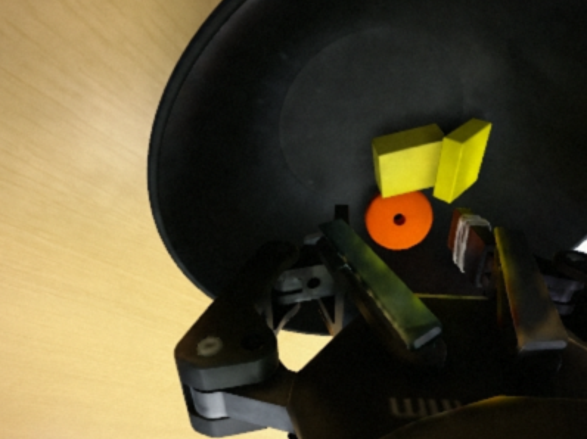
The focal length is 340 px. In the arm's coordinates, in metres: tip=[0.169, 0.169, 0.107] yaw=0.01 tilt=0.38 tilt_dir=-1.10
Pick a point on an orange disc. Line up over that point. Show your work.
Orange disc: at (404, 239)
Where the gripper would land: (391, 204)
Gap right in the picture: about 0.007 m
Gap up in the picture: about -0.018 m
Picture right, in the arm's axes = (cos(yaw), sin(yaw)) = (cos(0.01), sin(0.01)) = (1.000, 0.010)
Picture up, in the arm's axes = (-sin(yaw), cos(yaw)) = (-0.010, 1.000)
Move = gap right * picture right + gap up * picture up = 0.007 * (1.000, 0.010) + (-0.018) * (-0.010, 1.000) = (0.007, -0.018) m
Goal = tip + move = (0.169, 0.169) + (0.007, -0.018) = (0.176, 0.151) m
Distance to move = sqrt(0.007^2 + (-0.018)^2) = 0.019 m
Lined up before moving (within 0.02 m)? 0.019 < 0.02, so yes
